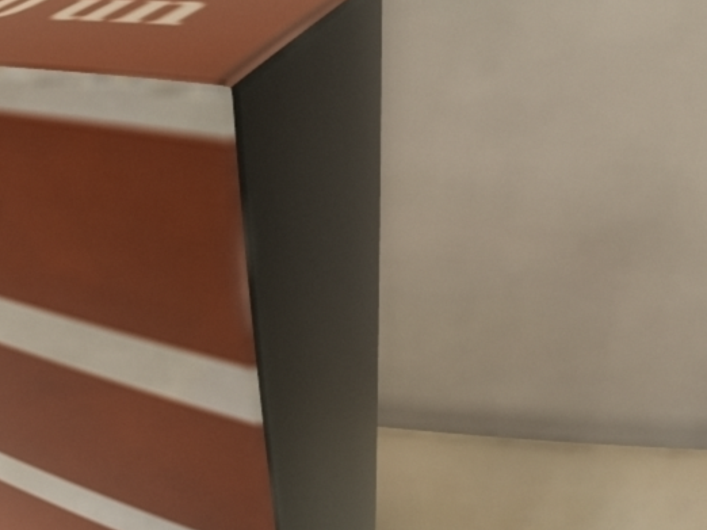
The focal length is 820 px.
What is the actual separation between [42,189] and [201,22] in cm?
1.3

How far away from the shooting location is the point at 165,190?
4.0cm

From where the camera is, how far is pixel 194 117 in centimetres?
3.7

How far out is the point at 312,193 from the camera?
1.87 inches

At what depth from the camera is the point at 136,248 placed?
0.04 meters

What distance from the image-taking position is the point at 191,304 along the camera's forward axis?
44 millimetres

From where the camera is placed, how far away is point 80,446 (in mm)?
58

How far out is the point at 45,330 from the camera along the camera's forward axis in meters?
0.05

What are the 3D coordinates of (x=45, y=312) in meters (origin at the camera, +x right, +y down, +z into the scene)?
(-0.020, 0.003, 0.050)

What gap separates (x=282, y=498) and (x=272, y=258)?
0.02 metres

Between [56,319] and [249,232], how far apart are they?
18 millimetres

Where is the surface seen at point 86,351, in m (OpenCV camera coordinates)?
(-0.017, 0.006, 0.051)

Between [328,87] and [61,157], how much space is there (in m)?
0.02

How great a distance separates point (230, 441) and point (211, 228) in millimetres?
16

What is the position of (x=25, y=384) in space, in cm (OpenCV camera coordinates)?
(-2.4, 0.9, 5.6)

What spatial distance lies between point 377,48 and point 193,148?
2.0 cm

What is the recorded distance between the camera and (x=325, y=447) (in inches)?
2.39

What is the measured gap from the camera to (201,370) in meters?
0.05
